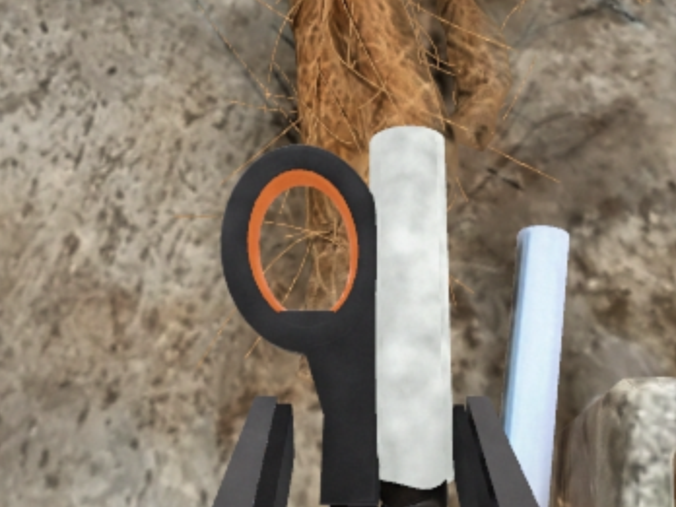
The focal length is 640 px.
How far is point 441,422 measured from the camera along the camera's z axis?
114 mm

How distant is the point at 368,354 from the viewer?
11.9cm

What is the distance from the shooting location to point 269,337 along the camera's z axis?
121mm

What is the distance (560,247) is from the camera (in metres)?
0.230

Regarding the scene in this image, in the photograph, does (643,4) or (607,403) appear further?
(643,4)

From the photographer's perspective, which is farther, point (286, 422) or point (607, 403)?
point (607, 403)

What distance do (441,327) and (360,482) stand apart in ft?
0.105

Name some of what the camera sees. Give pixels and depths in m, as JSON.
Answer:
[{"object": "scissors", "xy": [368, 399], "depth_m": 0.117}]

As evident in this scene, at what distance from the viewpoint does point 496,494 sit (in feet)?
0.303

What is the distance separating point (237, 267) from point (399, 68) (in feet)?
0.402

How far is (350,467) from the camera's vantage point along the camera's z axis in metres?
0.114

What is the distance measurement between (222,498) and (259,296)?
4.1 centimetres

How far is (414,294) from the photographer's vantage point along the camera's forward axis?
118mm

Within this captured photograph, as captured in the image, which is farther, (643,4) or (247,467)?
(643,4)

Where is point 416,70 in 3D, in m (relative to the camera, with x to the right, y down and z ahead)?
(0.027, -0.063, 0.223)

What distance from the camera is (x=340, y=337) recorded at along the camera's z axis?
0.120 meters

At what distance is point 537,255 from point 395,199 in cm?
12.2

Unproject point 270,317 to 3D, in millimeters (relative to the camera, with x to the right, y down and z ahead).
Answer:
(-13, 12, 122)
